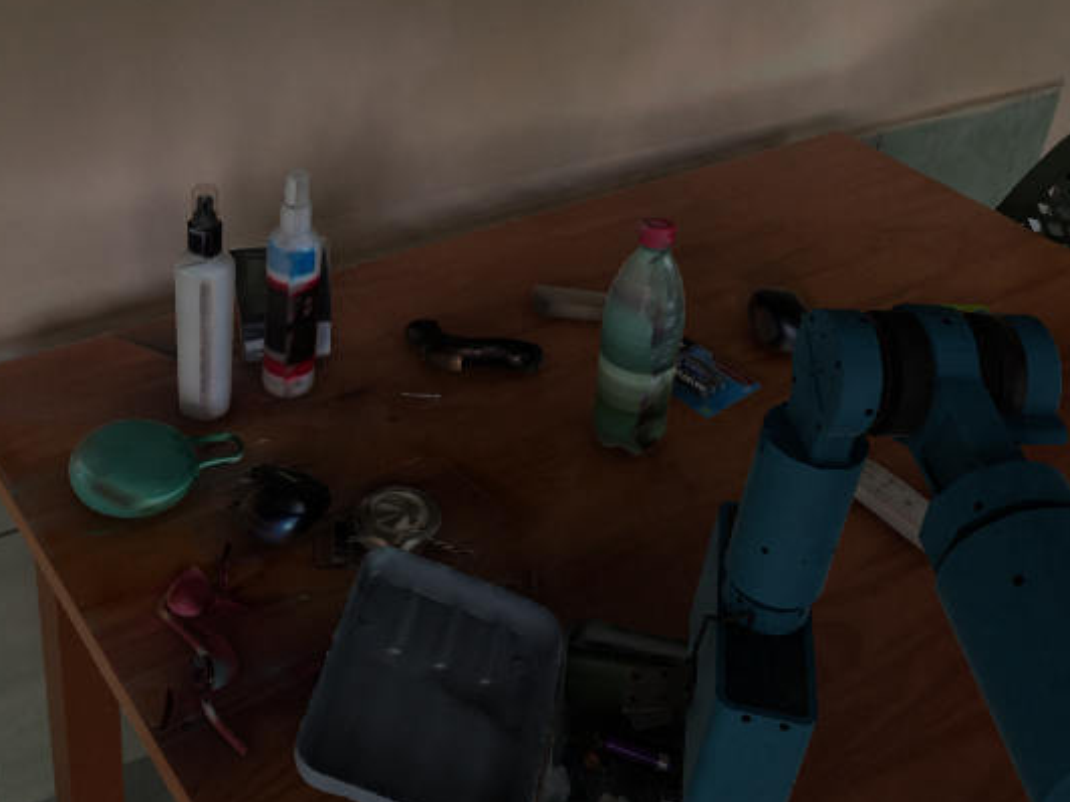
1. Does the green plastic bottle at <643, 367> measure wider than 10 cm across?
no
2. Whats the length of the green plastic bottle at <643, 367>
(Unit: cm) Reply in plain English.
Roughly 17.9 cm.
3. In terms of distance to the camera, which is greater: the green plastic bottle at <643, 367> or the pink sunglasses? Reply in plain English.
Probably the green plastic bottle.
